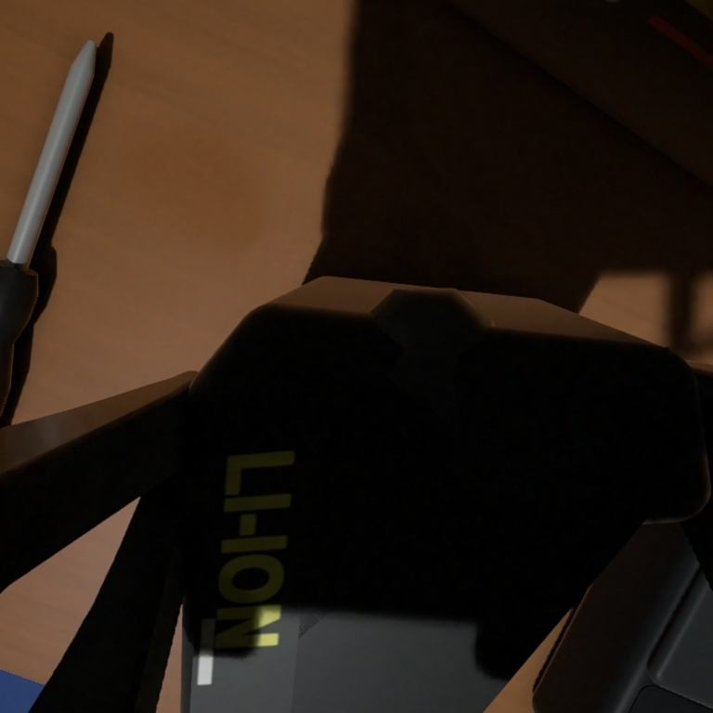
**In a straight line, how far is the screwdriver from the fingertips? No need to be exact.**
11 cm in a straight line.

